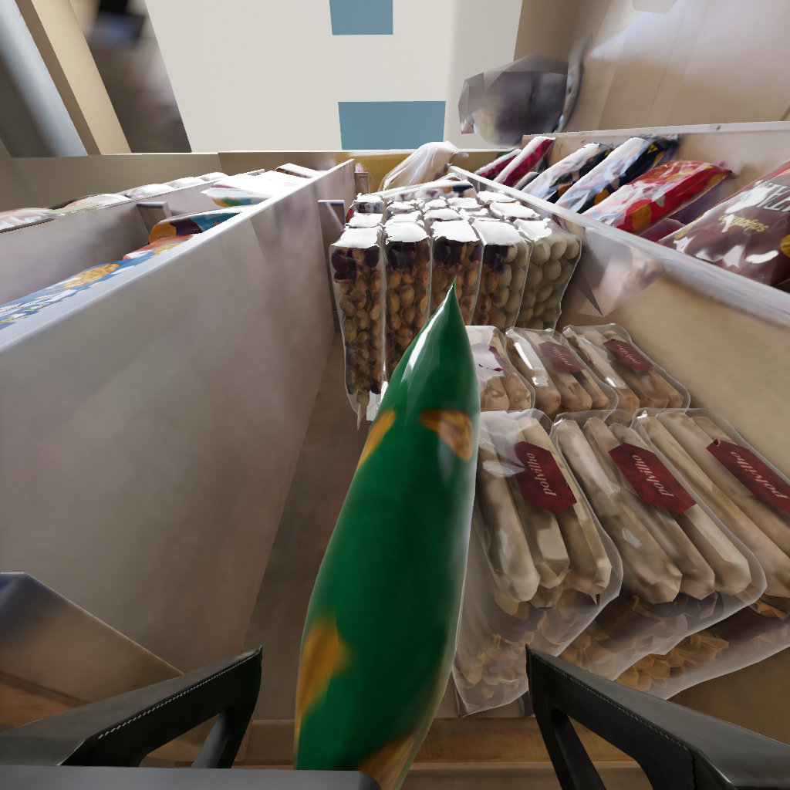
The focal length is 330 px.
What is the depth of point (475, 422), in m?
0.162
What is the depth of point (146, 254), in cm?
30.6
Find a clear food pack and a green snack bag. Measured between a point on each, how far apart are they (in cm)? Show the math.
Clear food pack: pixel (359, 287), depth ≈ 34.9 cm
Green snack bag: pixel (370, 573), depth ≈ 9.8 cm
Offset in the image plane ≈ 17.2 cm
Depth offset = 34.9 − 9.8 = 25.1 cm
Total distance = √(offset in the image plane² + depth offset²) = √(17.2² + 25.1²) = 30.4 cm
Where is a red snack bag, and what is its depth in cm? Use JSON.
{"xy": [644, 210], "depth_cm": 55.3}
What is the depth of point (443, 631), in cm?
9.9
